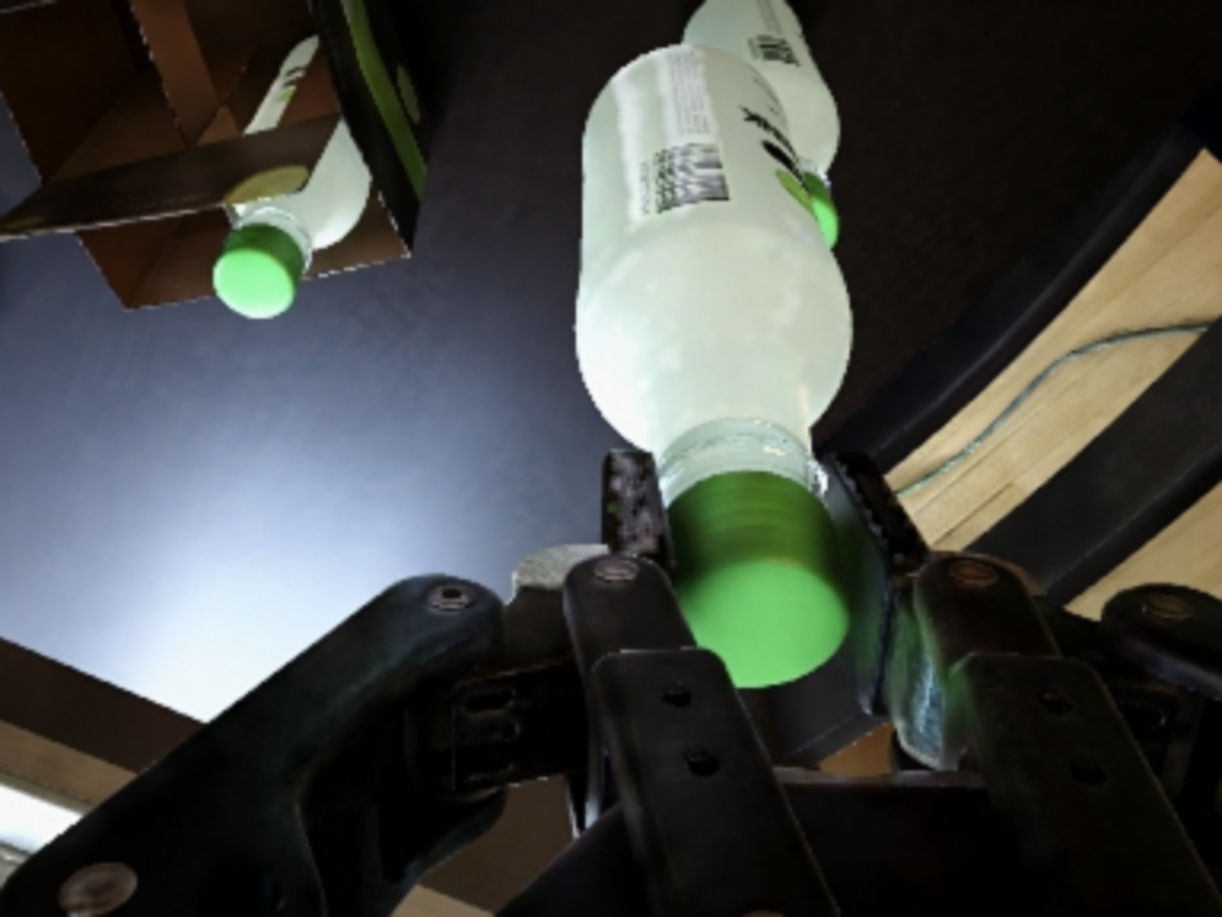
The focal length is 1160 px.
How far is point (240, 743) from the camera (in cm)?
9.9
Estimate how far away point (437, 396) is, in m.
0.590
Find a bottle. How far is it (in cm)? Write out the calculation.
Location: (679, 163)
Edge pixels: (579, 275), (842, 275)
Size in the image = 842 - 579 = 263 px
True size ≈ 4.5 cm
Depth = focal length × true size / size in the image = 1160 × 4.5 / 263 = 19.8 cm
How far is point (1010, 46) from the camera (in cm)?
47.2
